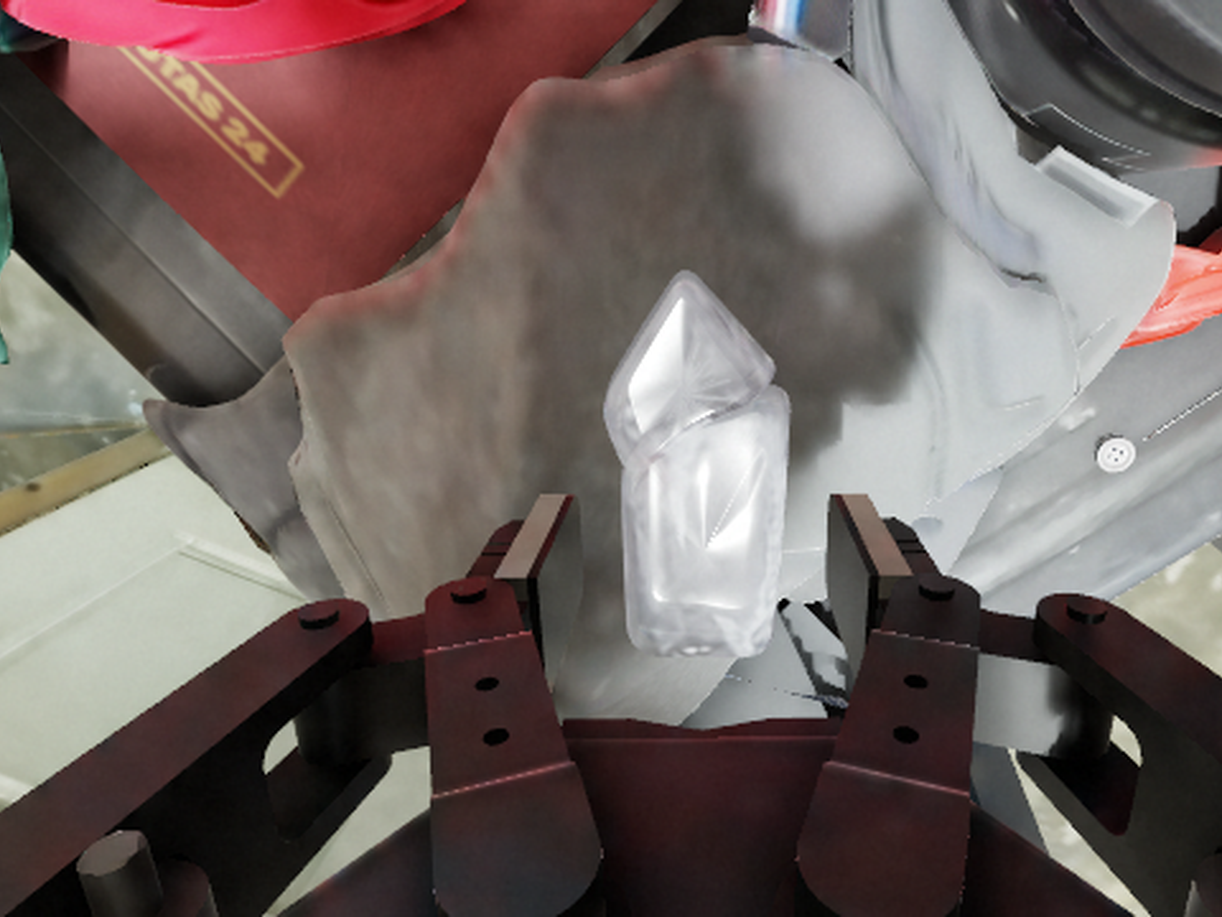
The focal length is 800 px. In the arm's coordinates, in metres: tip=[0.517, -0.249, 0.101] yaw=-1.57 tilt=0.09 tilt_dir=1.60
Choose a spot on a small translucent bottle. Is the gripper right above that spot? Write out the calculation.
Small translucent bottle: pixel (696, 592)
Where the gripper would land: (711, 514)
Error right in the image ~ -0.003 m
Error up in the image ~ -0.018 m
Image right, in the arm's axes = (cos(yaw), sin(yaw)) = (cos(-1.57), sin(-1.57)) = (0.001, -1.000)
Image up, in the arm's axes = (-sin(yaw), cos(yaw)) = (1.000, 0.001)
Move = error right * image right + error up * image up = -0.003 * (0.001, -1.000) + (-0.018) * (1.000, 0.001) = (-0.018, 0.003) m
Goal = tip + move = (0.517, -0.249) + (-0.018, 0.003) = (0.499, -0.246) m
Length of the move = sqrt((-0.018)**2 + 0.003**2) = 0.018 m
Lined up (within 0.02 m)? 0.018 < 0.02, so yes
